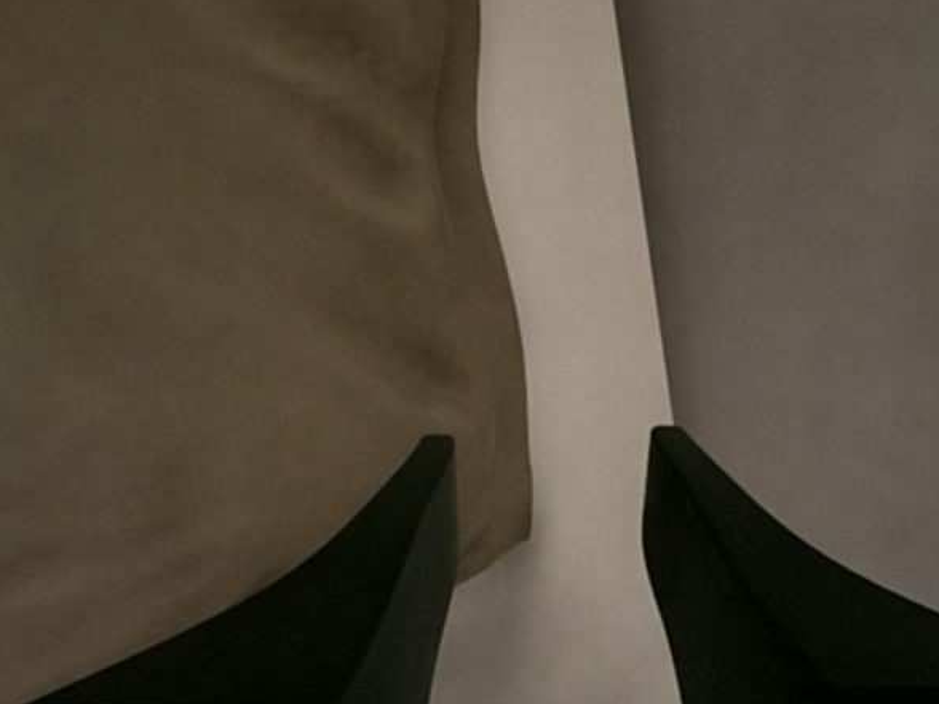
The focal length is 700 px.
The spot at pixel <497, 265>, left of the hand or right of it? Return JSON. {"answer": "left"}
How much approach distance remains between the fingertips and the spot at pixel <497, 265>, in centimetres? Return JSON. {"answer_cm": 6.3}
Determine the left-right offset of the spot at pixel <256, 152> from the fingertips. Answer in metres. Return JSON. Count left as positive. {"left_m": 0.053}
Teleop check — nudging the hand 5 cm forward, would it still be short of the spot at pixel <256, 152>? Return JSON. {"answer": false}
